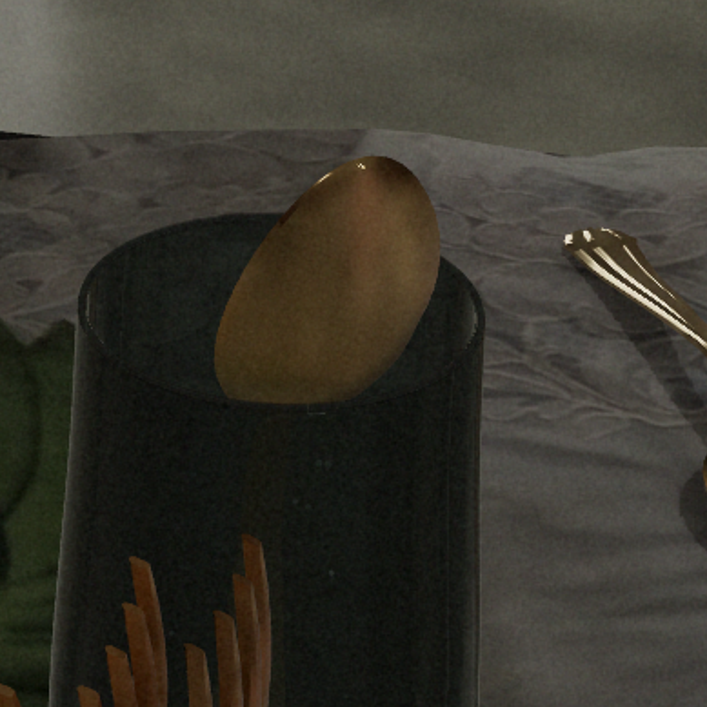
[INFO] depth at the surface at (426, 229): 0.479 m
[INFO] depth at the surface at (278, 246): 0.468 m
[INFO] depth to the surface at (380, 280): 0.476 m
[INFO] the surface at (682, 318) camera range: 0.735 m
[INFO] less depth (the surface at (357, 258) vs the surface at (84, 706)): the surface at (84, 706)
